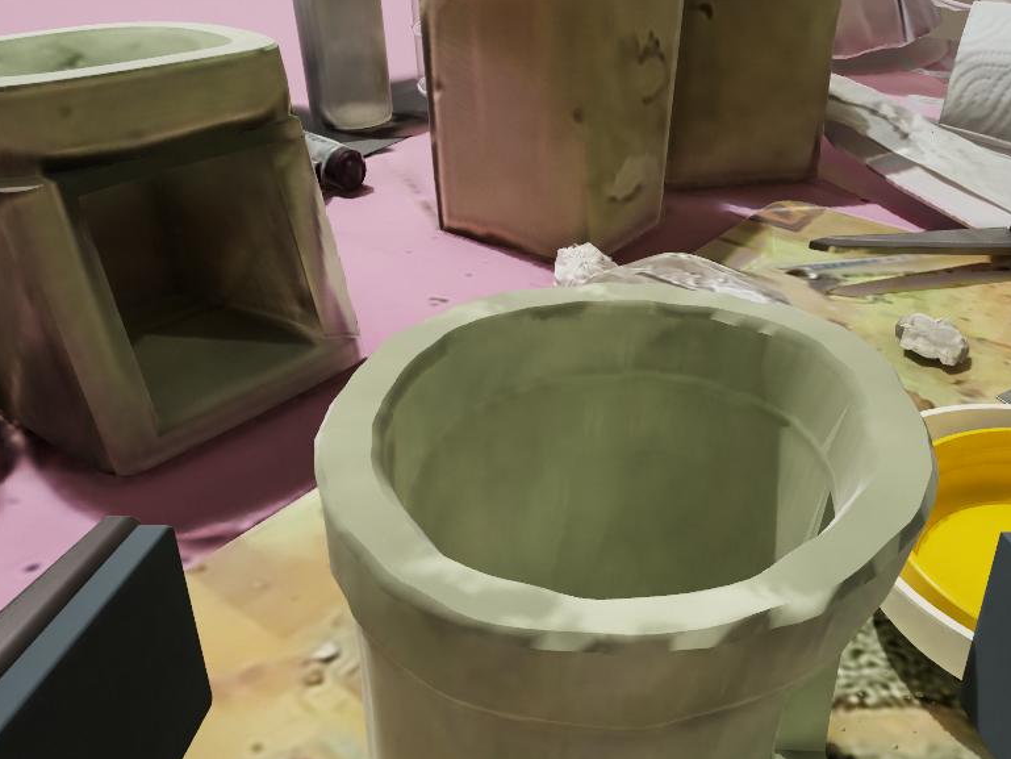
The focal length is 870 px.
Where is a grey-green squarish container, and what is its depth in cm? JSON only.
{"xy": [188, 249], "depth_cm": 26.9}
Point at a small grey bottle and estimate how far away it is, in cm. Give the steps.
Position in the image: (331, 23)
Endpoints: (302, 64), (386, 55)
Apparent size = √((386 - 302)² + (64 - 55)²) = 84 px
Physical size ≈ 4.1 cm
Depth = focal length × physical size / apparent size = 870 × 4.1 / 84 = 42.5 cm
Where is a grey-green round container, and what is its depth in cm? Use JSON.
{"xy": [682, 468], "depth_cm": 13.6}
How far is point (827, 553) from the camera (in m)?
0.08
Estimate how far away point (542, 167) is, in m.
0.30
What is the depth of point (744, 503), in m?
0.13
